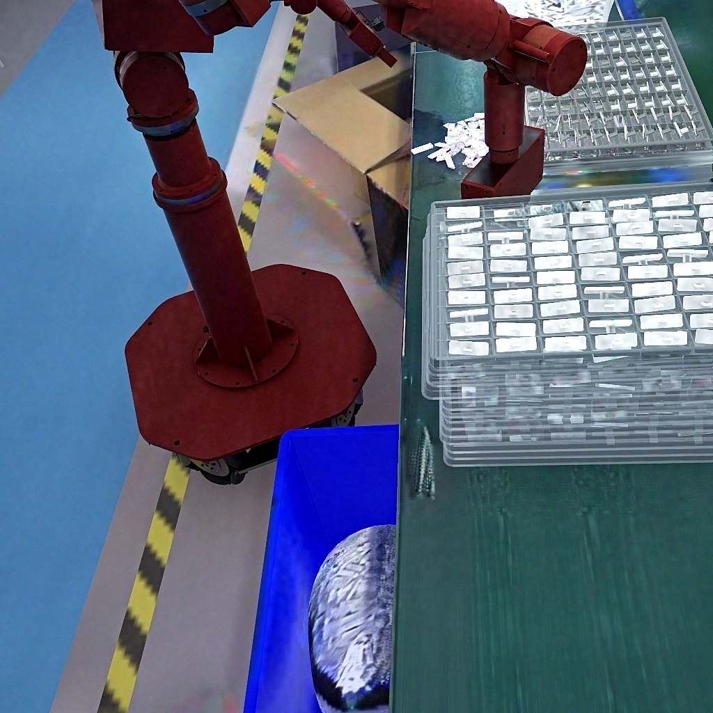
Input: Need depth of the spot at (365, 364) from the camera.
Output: 174.9 cm
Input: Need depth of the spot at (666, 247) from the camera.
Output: 77.7 cm
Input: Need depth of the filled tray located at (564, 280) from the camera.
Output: 76.1 cm
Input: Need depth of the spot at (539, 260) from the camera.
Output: 77.9 cm
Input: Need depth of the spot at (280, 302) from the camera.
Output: 193.4 cm
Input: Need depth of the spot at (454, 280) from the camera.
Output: 77.7 cm
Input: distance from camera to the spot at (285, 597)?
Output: 129.6 cm
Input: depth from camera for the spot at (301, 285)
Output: 197.0 cm
